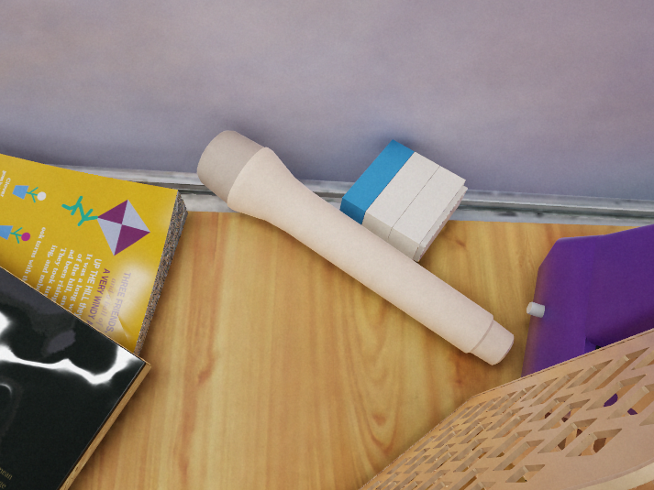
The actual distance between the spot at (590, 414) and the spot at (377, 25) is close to 23.2 centimeters.
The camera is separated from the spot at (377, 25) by 32.9 centimeters.
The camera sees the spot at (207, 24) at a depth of 32.6 centimeters.
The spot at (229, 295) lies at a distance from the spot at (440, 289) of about 13.8 centimeters.
